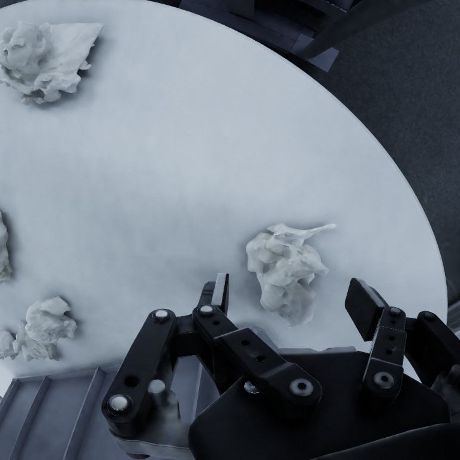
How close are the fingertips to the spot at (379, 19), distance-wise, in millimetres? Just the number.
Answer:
324
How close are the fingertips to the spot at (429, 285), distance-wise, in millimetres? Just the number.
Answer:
148
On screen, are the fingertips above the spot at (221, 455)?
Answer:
yes
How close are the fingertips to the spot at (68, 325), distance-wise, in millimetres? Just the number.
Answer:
224
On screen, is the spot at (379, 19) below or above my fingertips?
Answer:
above
